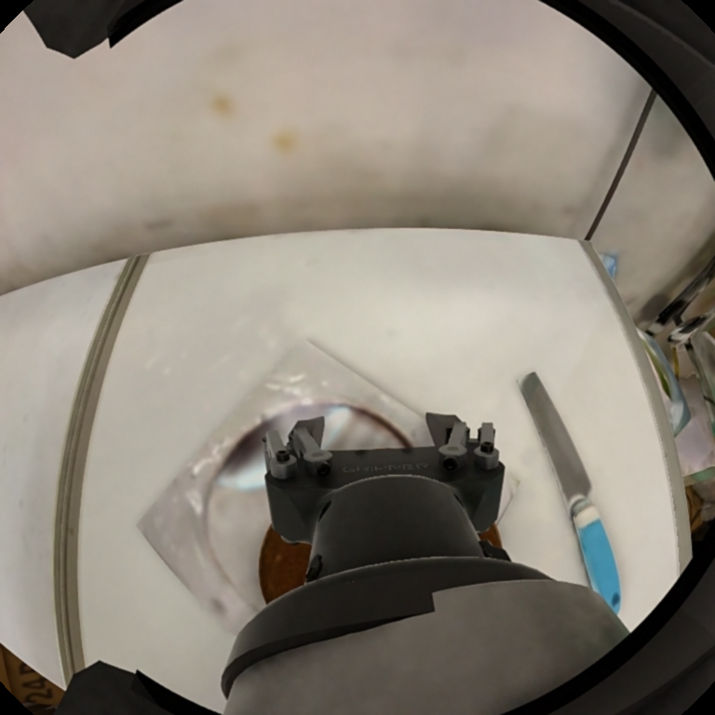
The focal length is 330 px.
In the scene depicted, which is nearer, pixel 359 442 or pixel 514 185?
pixel 359 442

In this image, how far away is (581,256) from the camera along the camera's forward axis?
13.09 inches

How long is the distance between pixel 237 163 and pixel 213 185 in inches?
1.83

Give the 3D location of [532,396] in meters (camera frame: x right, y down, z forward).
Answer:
(0.145, 0.032, 0.248)

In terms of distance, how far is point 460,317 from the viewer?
29.0 centimetres

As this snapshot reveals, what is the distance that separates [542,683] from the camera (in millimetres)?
17

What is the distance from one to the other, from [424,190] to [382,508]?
383 mm

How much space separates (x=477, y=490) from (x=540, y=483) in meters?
0.158

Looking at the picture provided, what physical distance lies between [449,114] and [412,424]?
12.13 inches

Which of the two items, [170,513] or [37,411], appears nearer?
[170,513]

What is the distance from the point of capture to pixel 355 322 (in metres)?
0.290

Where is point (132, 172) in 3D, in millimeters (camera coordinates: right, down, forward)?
(-280, -230, 302)

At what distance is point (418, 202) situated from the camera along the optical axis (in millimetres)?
380

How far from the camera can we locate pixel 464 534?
0.066 metres

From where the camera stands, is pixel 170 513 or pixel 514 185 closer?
pixel 170 513

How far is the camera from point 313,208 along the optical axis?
386mm

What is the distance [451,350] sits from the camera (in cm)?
27.4
